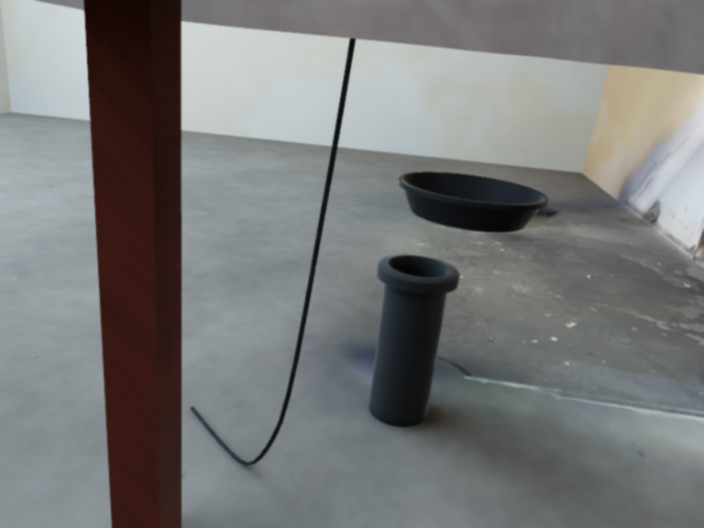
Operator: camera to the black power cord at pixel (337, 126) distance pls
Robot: 22.8in.
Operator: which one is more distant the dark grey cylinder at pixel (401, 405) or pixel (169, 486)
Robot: The dark grey cylinder at pixel (401, 405).
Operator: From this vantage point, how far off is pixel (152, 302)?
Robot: 20.3in.
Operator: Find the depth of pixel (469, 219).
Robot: 76.8in.
